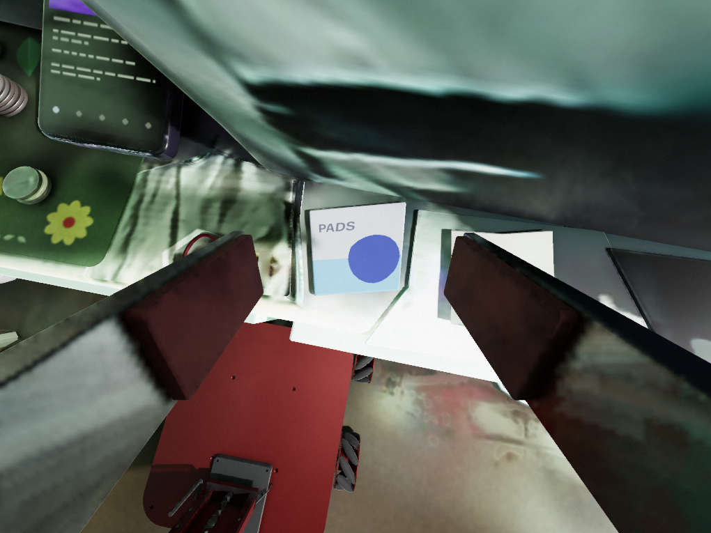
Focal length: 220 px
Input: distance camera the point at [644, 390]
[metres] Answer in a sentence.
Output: In camera coordinates, the point at [644, 390] has a depth of 0.027 m.
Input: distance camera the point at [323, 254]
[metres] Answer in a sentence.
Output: In camera coordinates, the point at [323, 254] has a depth of 0.127 m.
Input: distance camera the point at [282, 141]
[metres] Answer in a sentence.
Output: In camera coordinates, the point at [282, 141] has a depth of 0.099 m.
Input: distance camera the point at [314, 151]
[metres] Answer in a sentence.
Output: In camera coordinates, the point at [314, 151] has a depth of 0.102 m.
